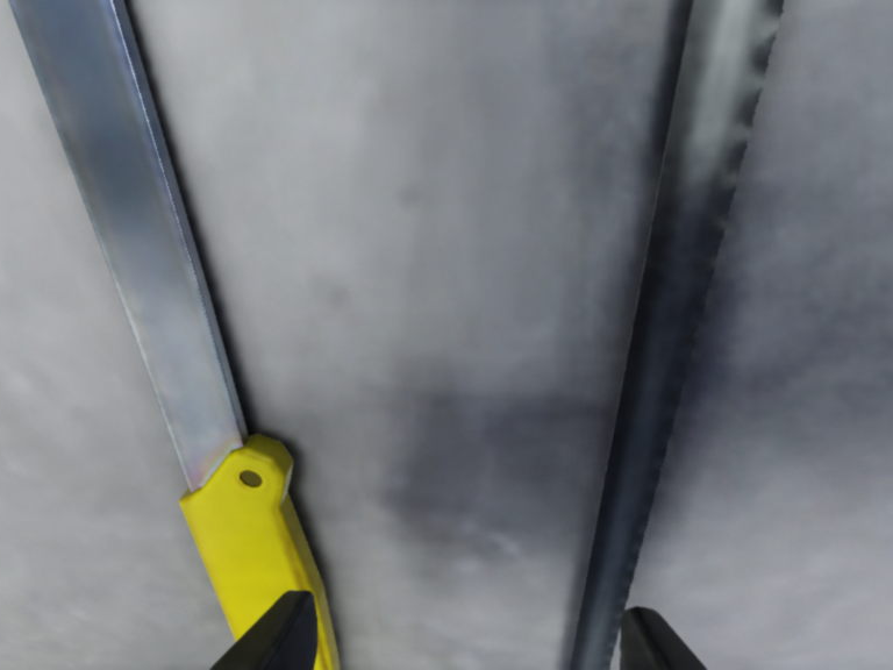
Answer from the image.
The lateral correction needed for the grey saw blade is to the right.
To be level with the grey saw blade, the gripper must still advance 1.6 cm.
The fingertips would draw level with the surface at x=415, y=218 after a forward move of 2.3 cm.
